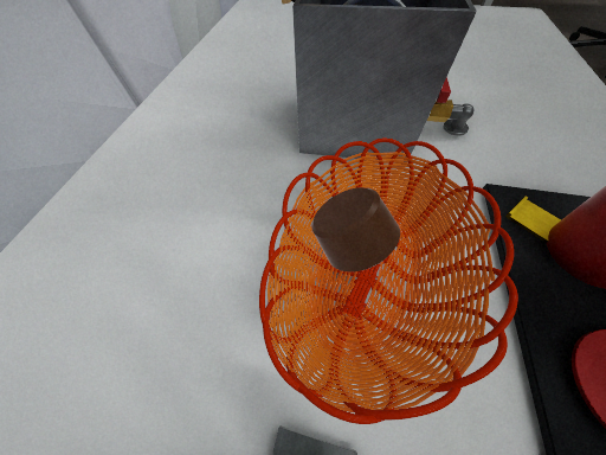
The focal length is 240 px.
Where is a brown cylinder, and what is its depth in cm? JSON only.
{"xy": [355, 218], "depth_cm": 14.2}
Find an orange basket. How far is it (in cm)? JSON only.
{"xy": [345, 365], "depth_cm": 14.0}
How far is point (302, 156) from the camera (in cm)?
25.5
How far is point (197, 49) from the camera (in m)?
0.396
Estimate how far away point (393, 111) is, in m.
0.203
